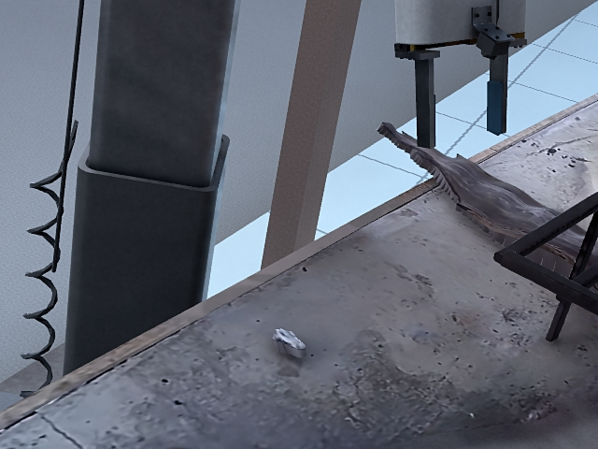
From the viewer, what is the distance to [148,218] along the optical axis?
1.10m

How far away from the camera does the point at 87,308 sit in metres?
1.16

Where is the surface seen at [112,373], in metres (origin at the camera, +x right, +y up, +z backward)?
(-0.134, -0.107, -0.797)

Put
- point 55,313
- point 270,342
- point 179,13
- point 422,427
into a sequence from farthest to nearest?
1. point 55,313
2. point 179,13
3. point 270,342
4. point 422,427

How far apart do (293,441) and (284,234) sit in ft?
4.63

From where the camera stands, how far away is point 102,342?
3.863ft

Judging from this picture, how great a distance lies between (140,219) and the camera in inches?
43.39

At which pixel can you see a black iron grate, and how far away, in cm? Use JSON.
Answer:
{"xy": [525, 268], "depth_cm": 73.1}

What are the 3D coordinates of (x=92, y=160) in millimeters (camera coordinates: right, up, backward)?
(-204, 63, -1087)

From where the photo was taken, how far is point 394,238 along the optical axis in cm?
104.1

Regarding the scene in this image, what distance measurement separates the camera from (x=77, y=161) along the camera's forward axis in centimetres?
296.2

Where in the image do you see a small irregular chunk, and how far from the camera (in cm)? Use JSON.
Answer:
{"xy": [290, 340], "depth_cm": 84.7}

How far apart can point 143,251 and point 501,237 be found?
0.36 m

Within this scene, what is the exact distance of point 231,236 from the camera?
2749 millimetres

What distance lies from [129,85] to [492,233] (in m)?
0.37

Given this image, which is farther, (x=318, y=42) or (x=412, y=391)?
(x=318, y=42)

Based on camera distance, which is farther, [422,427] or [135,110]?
[135,110]

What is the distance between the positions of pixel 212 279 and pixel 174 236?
146.2 centimetres

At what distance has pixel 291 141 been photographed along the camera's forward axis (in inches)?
82.06
